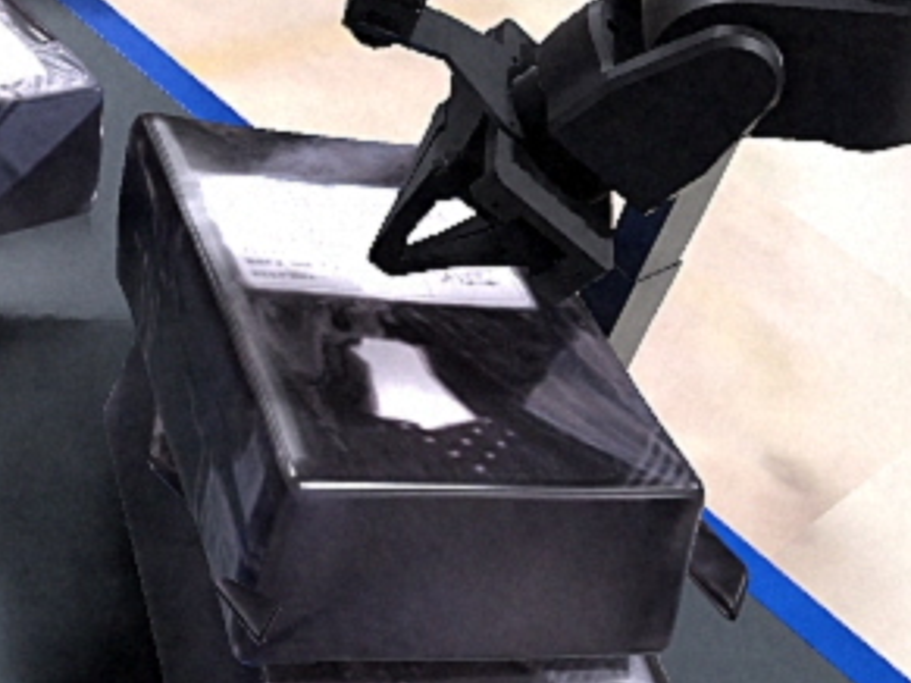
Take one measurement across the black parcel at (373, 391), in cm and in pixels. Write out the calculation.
True size ≈ 22.3 cm
Endpoints: (172, 454), (594, 322)
Size in the image = √((594 - 172)² + (454 - 322)²) = 442 px
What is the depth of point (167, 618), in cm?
81.7
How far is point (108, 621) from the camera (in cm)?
84.2
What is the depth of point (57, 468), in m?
0.92
